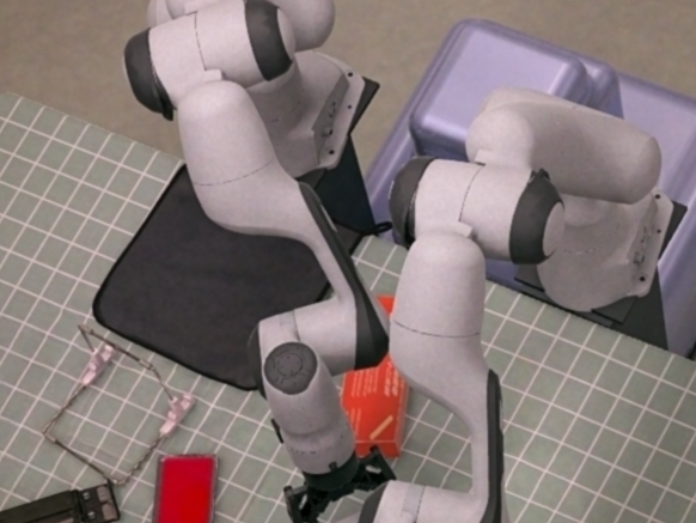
Operator: distance from camera to point (136,178)? A rough figure will do.
Robot: 4.7 metres.
Operator: Tell me how far into the scene point (44,254) sits, measured from the camera. A rough figure will do.
Robot: 4.7 metres.
Operator: For this image, determine the depth of the wire rack stand at (175,413). A rough figure will do.
Robot: 4.5 metres.
Operator: please estimate depth for the black folded stand at (35,521)
A rough figure will do.
Robot: 4.4 metres.
Operator: Can you tell how far point (60,235) is from the camera? A rough figure will do.
Robot: 4.7 metres.
Operator: From this vantage point, how far off is point (372,210)? A rough figure will do.
Robot: 5.0 metres.
Operator: Check whether the distance from the camera to point (690,439) is below 2 metres. Write 1 for yes and 0 for no.
Robot: 0
Operator: the depth at point (450,478)? A rough figure will do.
Robot: 4.4 metres.
